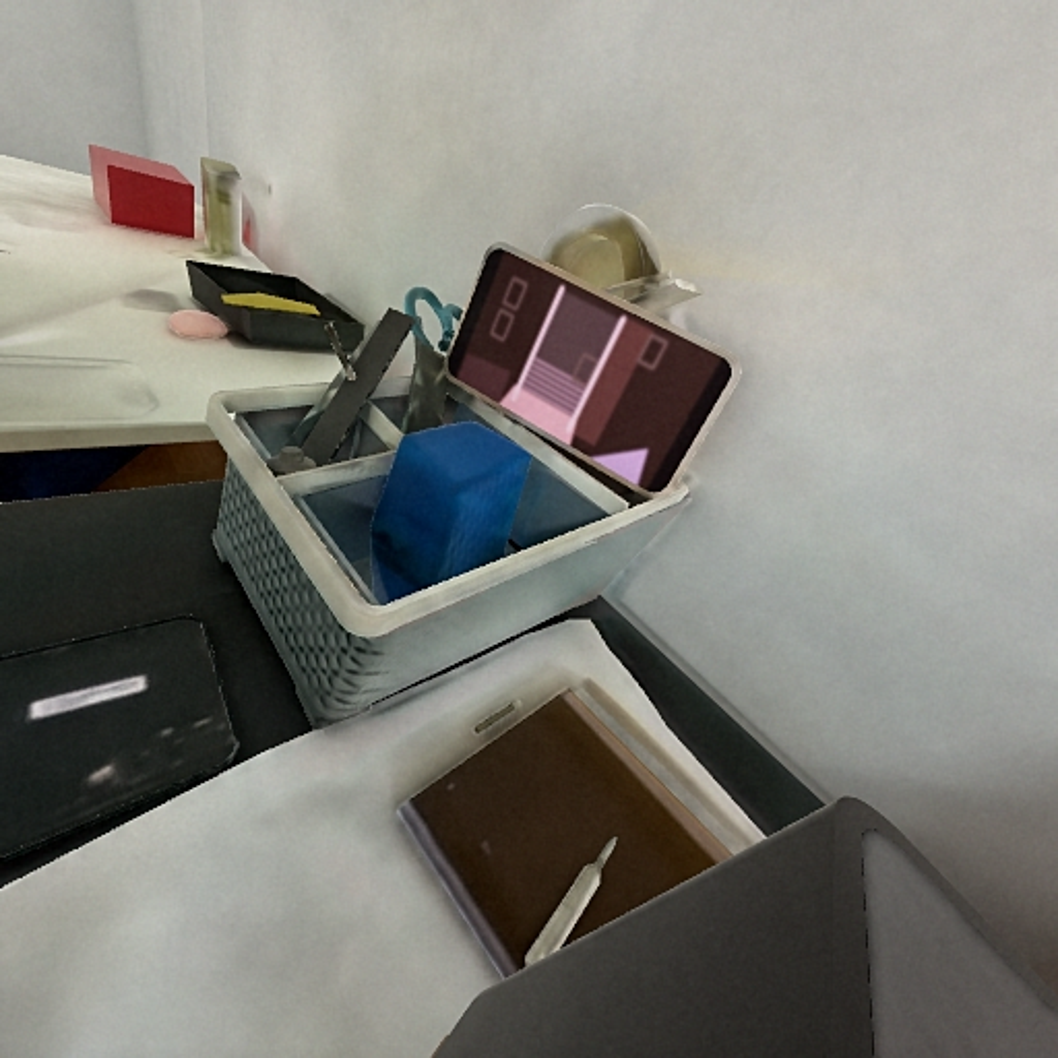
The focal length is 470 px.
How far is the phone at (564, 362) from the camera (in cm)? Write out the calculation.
Real span ≈ 16.7 cm
Endpoints: (463, 312), (706, 433)
Apparent span = √((706 − 463)² + (433 − 312)²) = 271 px
Depth = focal length × real span / apparent span = 470 × 16.7 / 271 = 29.0 cm
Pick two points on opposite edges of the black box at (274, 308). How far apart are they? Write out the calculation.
Real span ≈ 17.7 cm
Endpoints: (192, 295), (361, 322)
Apparent span = √((361 − 192)² + (322 − 295)²) = 171 px
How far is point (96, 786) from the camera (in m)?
0.16
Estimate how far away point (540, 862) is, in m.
0.18
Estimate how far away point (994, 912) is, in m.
0.23
